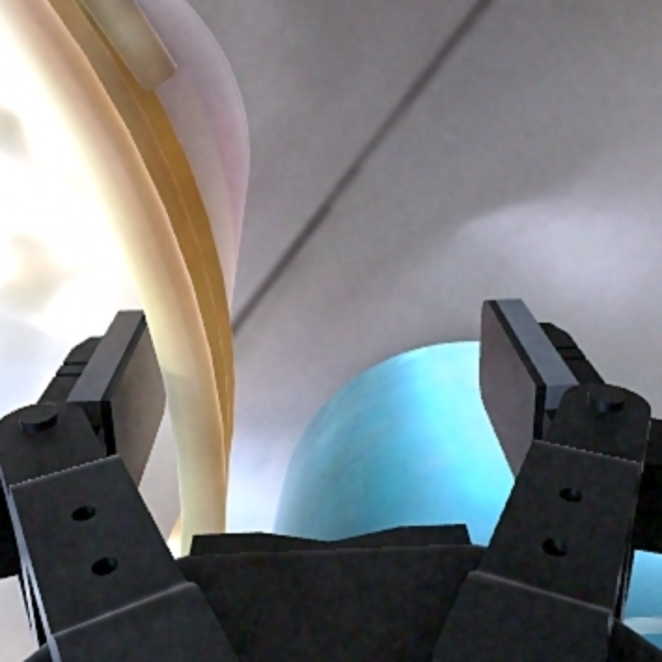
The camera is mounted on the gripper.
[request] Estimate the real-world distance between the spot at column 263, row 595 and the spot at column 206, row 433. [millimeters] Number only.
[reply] 58
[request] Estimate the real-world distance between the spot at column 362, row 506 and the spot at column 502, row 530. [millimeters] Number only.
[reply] 312
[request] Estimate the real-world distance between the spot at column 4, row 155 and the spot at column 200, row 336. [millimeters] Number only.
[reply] 82
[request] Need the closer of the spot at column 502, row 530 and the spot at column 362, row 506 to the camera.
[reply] spot at column 502, row 530
